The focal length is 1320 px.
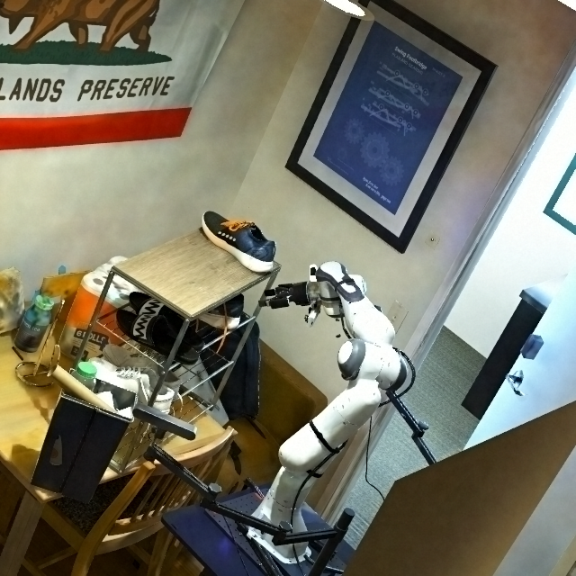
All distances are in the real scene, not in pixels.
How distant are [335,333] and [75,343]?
3.710 ft

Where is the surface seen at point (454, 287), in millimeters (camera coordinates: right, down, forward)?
(621, -2, 4894)

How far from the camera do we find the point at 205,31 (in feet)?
15.195

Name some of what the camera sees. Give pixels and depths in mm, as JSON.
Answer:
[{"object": "navy sneaker", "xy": [241, 238], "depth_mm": 4286}, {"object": "black slide", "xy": [146, 328], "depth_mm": 4023}, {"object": "metal shoe rack", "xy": [197, 263], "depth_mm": 4194}, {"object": "black bin", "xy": [87, 445], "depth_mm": 3856}]

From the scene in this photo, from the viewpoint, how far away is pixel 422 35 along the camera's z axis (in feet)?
15.742

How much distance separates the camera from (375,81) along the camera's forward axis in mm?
4944

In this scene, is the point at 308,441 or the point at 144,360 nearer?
the point at 308,441

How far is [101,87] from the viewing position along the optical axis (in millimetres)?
4391

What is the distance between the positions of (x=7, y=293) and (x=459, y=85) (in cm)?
175.8

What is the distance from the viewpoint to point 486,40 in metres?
4.656

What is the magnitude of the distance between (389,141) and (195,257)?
42.71 inches

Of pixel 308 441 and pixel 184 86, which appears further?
pixel 184 86

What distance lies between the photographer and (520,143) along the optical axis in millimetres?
4613

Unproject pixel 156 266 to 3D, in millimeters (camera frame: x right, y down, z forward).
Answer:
(-407, -65, 4062)

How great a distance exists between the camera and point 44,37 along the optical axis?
4.061m

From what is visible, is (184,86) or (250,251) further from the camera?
(184,86)

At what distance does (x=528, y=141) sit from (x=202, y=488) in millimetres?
1912

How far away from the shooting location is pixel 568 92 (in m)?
4.574
